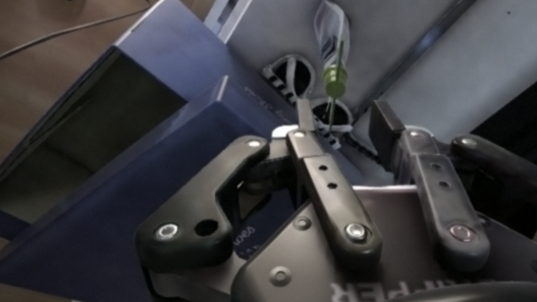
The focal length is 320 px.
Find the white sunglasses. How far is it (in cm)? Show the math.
Position in the image: (298, 72)
Opposite edges: (278, 89), (306, 61)
Size in the image = sqrt((306 - 278)^2 + (89 - 61)^2) = 40 px
Real size ≈ 4.0 cm
Distance from the camera = focal length * real size / size in the image = 320 * 4.0 / 40 = 32.0 cm
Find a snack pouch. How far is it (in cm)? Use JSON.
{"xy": [334, 22], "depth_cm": 22.2}
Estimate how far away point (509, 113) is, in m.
0.311
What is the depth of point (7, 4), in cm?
87.3
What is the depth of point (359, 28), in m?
0.304
